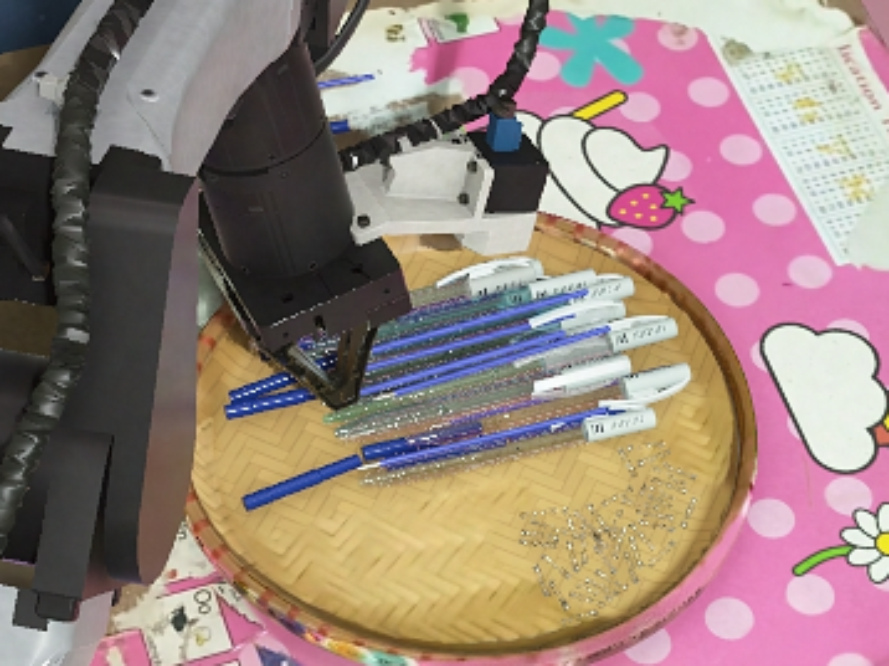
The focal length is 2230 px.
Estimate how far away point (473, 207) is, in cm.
95.0
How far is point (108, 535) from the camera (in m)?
0.644
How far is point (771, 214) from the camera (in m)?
1.146
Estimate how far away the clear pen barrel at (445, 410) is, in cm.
104.5
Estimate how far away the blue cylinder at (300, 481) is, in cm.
102.5
